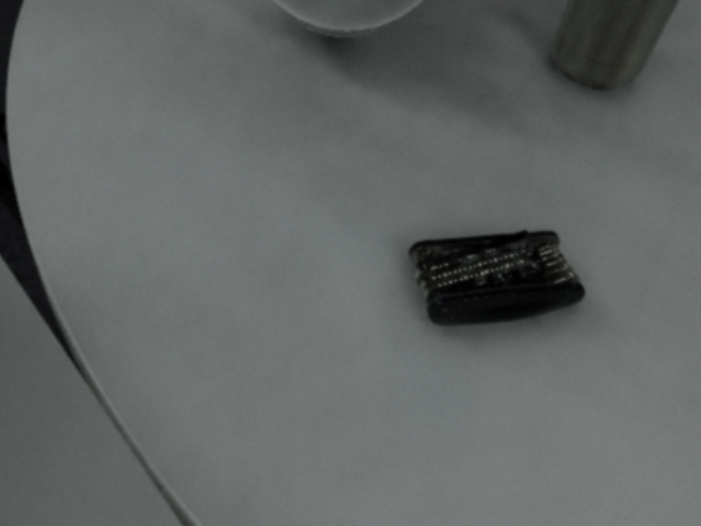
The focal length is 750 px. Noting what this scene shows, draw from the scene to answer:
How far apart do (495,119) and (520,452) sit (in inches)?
9.51

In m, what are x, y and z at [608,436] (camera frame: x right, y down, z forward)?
(0.126, 0.084, 0.391)

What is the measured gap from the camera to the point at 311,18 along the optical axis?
489mm

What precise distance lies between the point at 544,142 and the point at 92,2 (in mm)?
358

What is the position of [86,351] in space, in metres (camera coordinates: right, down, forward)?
(-0.135, 0.044, 0.383)

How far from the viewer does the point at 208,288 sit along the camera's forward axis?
0.41 meters

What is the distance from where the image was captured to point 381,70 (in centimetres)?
54.5

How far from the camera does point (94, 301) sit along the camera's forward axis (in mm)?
401

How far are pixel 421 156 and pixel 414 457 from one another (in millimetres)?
204

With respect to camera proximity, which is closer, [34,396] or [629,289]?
[34,396]

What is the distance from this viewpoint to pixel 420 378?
1.303 feet

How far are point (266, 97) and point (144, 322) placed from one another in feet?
0.64

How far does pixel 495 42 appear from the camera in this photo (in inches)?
22.88

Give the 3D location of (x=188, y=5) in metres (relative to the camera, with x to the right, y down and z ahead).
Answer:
(-0.128, -0.204, 0.569)

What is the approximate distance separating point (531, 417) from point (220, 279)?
178mm

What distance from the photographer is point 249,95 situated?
513 mm

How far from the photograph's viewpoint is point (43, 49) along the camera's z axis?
1.700ft

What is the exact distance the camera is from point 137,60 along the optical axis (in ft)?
1.71

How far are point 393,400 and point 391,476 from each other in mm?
38
